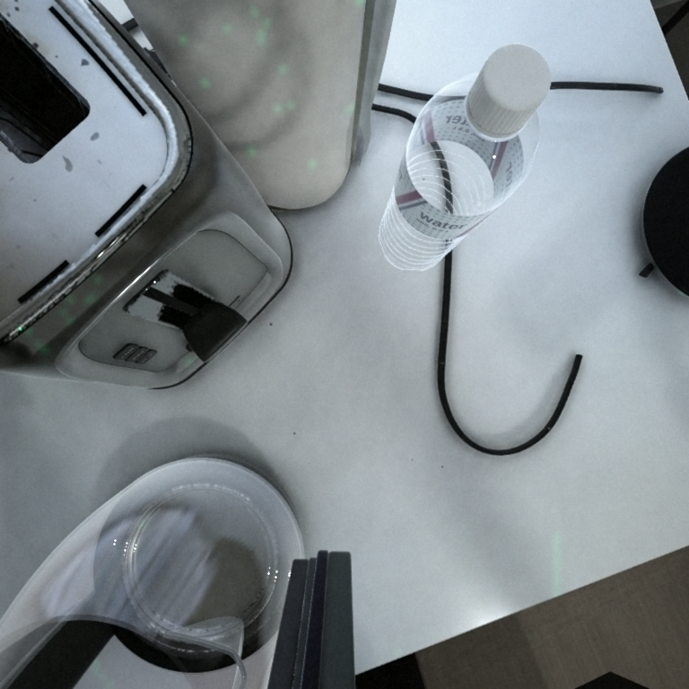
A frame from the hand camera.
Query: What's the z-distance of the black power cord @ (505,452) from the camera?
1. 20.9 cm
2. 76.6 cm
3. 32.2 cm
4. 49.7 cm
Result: 3
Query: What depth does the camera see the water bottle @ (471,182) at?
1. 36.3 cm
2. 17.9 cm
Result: 2
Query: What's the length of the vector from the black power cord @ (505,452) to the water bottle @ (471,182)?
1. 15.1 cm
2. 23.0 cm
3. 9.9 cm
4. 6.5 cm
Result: 2
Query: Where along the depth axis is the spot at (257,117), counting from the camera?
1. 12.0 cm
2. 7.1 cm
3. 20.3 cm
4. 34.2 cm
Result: 3
